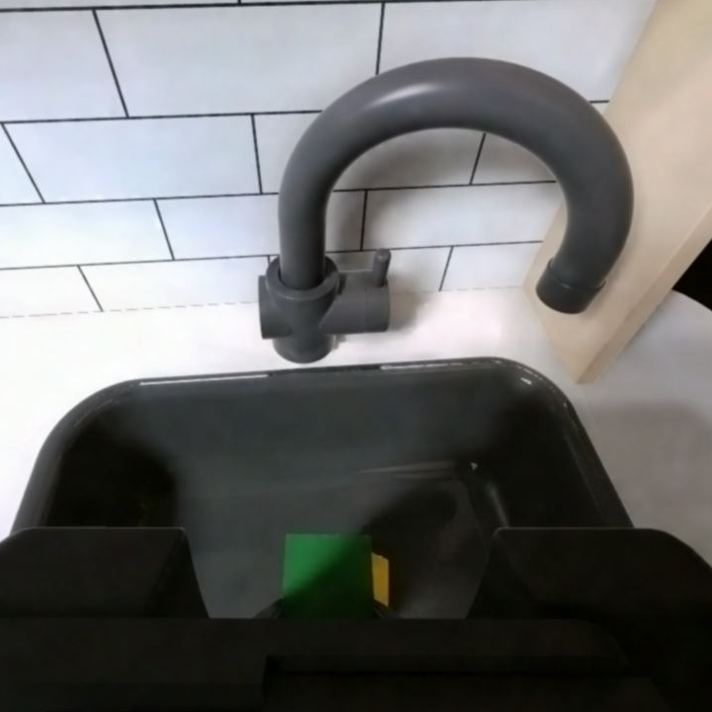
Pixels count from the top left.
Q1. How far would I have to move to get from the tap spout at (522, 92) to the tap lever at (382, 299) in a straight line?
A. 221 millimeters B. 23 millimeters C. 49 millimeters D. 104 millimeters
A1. D

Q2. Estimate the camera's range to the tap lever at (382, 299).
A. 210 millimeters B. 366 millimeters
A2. A

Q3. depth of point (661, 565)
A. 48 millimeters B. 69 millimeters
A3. A

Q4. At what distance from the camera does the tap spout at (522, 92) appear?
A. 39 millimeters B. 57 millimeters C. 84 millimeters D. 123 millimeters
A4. D

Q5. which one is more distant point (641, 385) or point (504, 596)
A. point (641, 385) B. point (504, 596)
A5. A

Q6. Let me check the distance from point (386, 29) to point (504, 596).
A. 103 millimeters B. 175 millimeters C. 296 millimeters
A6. B

